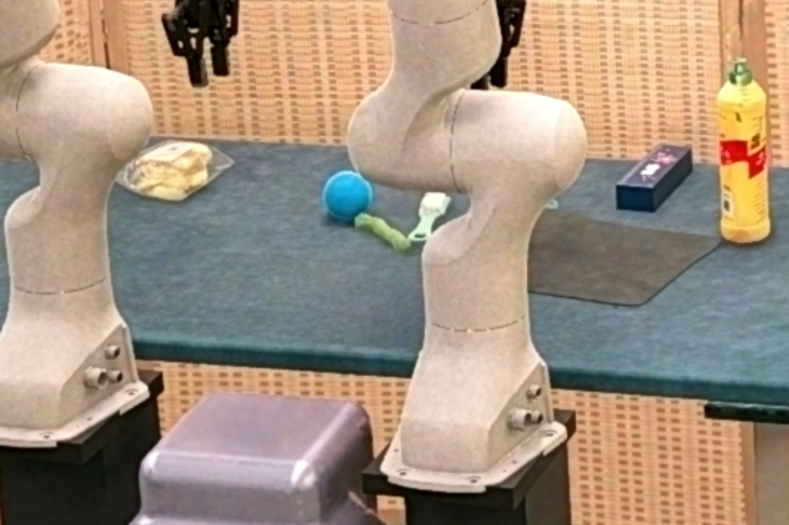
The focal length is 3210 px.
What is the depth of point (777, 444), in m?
4.038
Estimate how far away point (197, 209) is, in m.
4.241
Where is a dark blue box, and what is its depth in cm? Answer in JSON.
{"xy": [655, 176], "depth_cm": 418.3}
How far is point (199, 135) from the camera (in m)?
4.714
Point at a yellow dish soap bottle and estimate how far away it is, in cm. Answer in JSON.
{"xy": [737, 101], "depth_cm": 398.1}
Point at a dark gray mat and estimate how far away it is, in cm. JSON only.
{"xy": [597, 265], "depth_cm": 398.4}
